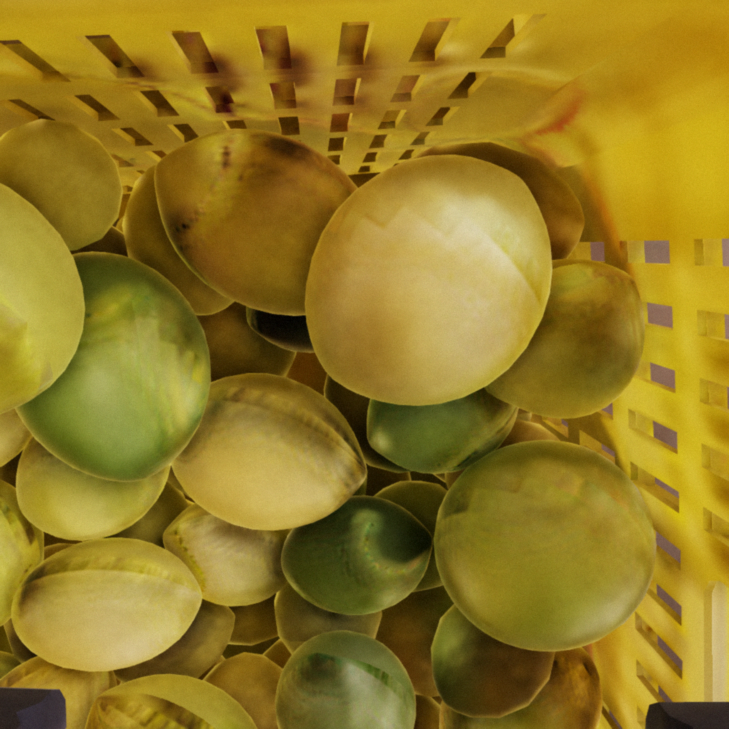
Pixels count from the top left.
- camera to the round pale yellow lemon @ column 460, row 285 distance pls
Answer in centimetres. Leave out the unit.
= 14.1
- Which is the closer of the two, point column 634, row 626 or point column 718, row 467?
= point column 718, row 467
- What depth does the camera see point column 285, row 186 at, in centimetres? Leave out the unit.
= 17.5
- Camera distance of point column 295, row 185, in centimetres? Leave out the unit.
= 17.6
